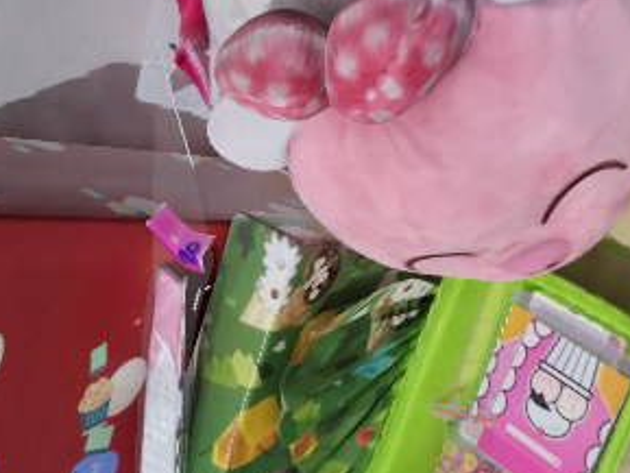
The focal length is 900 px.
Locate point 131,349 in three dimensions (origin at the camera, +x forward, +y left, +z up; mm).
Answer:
(529, 104, -64)

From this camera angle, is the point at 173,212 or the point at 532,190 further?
the point at 173,212

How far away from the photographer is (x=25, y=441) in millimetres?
501

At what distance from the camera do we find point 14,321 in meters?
0.467

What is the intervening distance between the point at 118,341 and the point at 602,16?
1.024 feet

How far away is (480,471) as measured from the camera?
0.598 meters

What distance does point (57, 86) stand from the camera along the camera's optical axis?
531mm

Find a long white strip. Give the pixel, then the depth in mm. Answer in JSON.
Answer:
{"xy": [158, 402], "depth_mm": 533}

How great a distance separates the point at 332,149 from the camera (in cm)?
43.4

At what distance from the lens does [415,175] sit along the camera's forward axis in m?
0.415

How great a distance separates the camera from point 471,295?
590 mm

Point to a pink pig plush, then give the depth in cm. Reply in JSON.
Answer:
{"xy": [517, 105], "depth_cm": 40.0}

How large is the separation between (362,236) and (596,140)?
13.1 centimetres

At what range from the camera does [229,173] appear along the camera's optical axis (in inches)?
26.67

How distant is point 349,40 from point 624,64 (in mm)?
140

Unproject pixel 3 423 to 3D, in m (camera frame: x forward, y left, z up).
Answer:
(0.486, 0.160, -0.096)

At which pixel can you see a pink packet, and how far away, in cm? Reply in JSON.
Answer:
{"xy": [482, 397], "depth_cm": 59.8}

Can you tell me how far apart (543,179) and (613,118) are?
0.142 feet

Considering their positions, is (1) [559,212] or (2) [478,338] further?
(2) [478,338]
